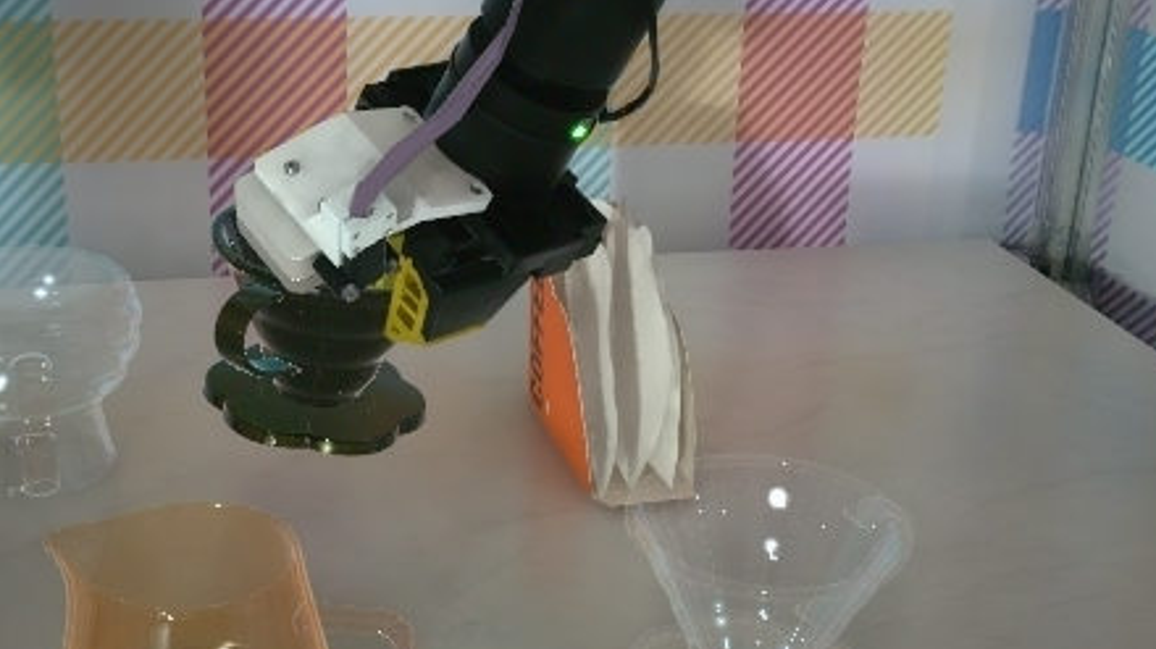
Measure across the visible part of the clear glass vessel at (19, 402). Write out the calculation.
True size ≈ 12.2 cm
Endpoints: (19, 246), (19, 496)
Size in pixels = 496 − 246 = 250 px
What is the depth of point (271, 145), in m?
1.03
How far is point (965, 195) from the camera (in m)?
1.16
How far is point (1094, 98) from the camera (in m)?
1.14
